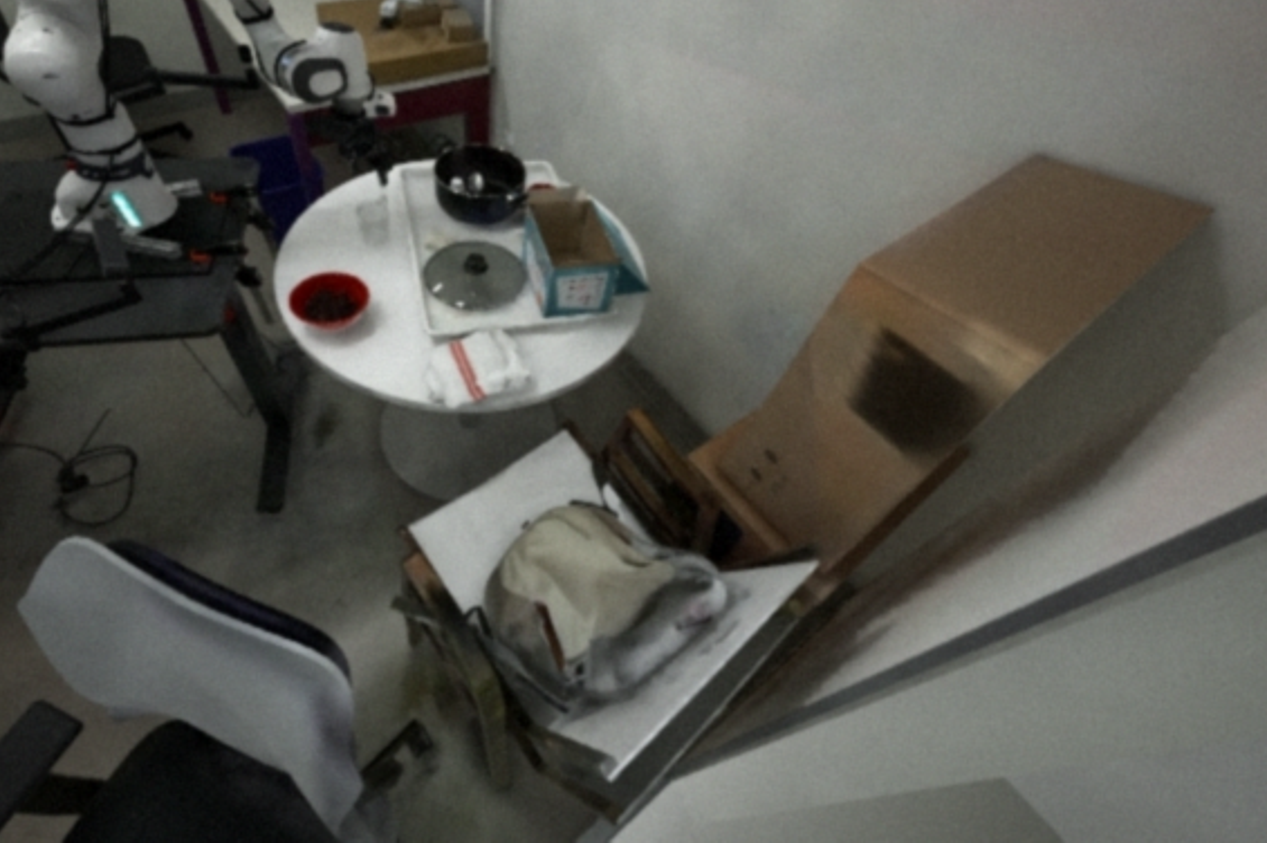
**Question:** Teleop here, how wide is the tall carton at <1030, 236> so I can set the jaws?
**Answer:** Around 22.1 cm.

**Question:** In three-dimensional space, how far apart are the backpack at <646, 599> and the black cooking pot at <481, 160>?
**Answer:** Around 125.5 cm.

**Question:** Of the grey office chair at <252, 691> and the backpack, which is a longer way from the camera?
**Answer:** The backpack.

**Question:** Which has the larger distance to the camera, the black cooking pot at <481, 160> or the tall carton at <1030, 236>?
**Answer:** The black cooking pot.

